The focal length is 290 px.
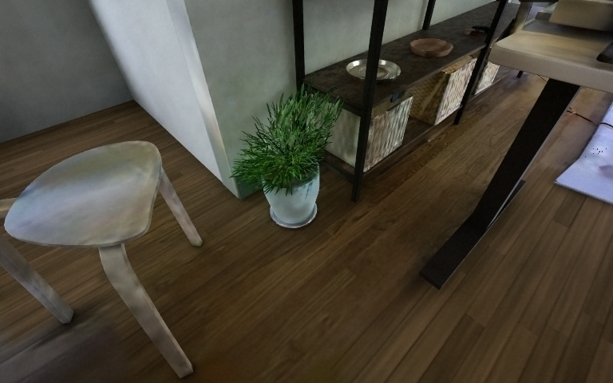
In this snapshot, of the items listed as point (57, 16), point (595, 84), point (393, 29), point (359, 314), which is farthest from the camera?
point (57, 16)

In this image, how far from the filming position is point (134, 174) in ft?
2.019

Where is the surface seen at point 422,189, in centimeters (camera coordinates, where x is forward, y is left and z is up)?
(123.2, -50.2, 0.9)

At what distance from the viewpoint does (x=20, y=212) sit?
0.535 meters

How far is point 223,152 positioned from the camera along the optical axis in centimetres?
106.7

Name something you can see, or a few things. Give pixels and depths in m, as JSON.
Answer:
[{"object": "potted plant", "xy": [288, 203], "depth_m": 0.979}, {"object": "stool", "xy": [57, 212], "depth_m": 0.536}, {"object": "clay saucer", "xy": [433, 49], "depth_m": 1.246}]

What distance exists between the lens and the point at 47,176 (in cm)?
61.0

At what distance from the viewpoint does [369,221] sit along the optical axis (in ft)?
3.650

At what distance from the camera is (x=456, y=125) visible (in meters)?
1.588

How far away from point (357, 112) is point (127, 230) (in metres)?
0.722

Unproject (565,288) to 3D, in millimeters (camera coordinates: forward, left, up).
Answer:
(898, -816, -305)

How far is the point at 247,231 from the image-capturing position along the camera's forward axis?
1092 mm

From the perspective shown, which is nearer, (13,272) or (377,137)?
(13,272)

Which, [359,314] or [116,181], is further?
[359,314]

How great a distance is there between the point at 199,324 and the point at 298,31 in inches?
38.63

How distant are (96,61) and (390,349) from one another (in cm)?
210.7

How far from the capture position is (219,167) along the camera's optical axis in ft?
3.915

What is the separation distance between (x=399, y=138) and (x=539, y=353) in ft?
2.733
